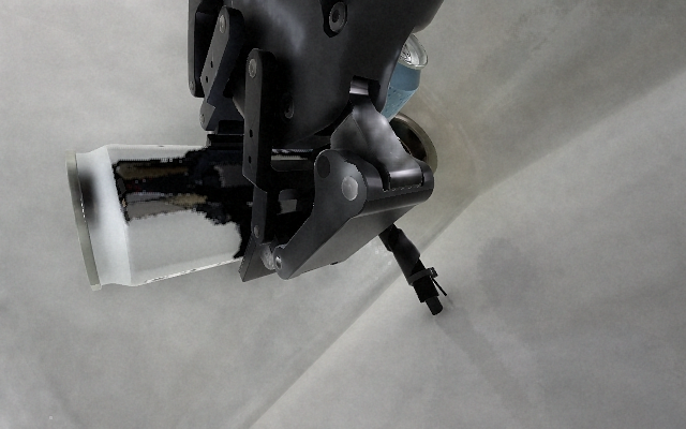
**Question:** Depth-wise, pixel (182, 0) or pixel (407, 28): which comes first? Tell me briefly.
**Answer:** Pixel (407, 28) is nearer the lens.

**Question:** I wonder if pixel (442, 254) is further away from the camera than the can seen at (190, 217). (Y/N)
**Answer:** Y

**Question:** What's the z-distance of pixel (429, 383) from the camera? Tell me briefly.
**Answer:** Close to 0.078 metres.

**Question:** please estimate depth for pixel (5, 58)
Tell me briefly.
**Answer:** Roughly 0.187 metres.

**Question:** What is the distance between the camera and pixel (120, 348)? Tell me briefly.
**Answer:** That's 0.146 metres.

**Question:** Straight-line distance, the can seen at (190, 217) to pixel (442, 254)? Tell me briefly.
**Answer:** Roughly 0.159 metres in a straight line.

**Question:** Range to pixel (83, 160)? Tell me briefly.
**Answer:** I'd say 0.097 metres.

